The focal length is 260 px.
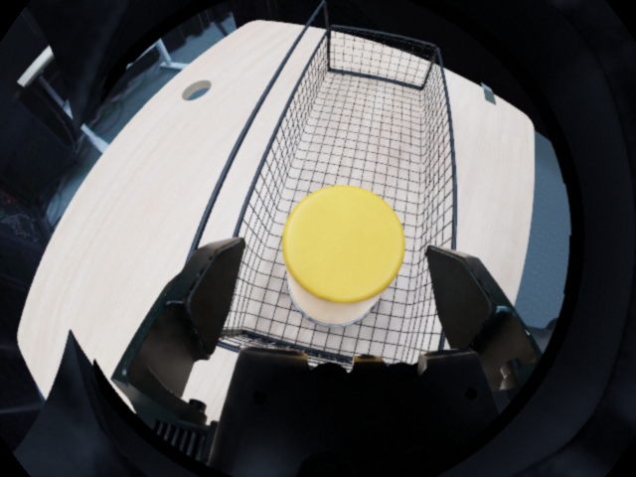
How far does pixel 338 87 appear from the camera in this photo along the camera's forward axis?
313 millimetres

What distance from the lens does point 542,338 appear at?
0.633 feet

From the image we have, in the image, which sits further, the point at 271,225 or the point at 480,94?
the point at 480,94

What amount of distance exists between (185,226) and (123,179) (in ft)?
0.474

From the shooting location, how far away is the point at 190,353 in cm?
7.0

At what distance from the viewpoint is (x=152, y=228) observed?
252 millimetres

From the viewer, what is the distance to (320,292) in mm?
110

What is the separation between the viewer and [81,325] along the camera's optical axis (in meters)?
0.214

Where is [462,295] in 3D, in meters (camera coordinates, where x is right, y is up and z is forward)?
(0.049, -0.019, 0.076)

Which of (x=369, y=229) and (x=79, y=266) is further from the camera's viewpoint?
(x=79, y=266)

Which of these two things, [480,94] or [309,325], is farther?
[480,94]

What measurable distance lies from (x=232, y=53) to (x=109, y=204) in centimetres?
32.6

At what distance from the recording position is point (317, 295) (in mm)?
111

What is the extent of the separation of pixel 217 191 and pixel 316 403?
4.93 inches

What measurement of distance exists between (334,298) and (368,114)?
26.5 cm

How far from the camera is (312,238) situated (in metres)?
0.118

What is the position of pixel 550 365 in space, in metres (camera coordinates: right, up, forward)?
(0.014, -0.008, 0.010)
